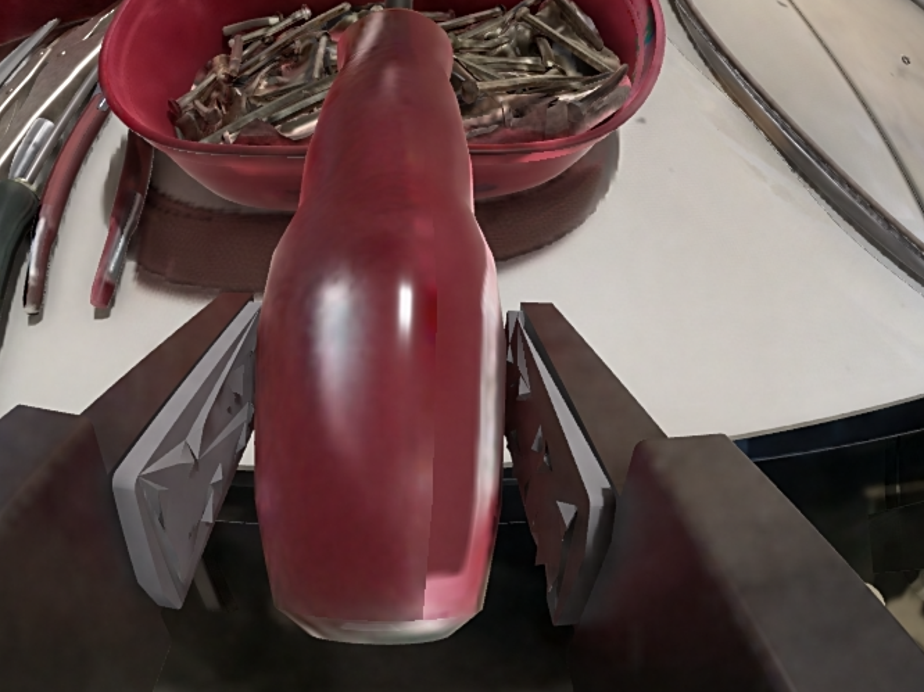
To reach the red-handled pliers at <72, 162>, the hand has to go left.
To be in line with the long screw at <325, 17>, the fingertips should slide 38mm left.
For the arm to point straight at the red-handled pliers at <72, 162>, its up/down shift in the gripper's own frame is 21mm up.
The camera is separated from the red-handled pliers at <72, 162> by 198mm.
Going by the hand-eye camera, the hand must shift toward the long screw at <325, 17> up.
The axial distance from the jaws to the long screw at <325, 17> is 185mm.
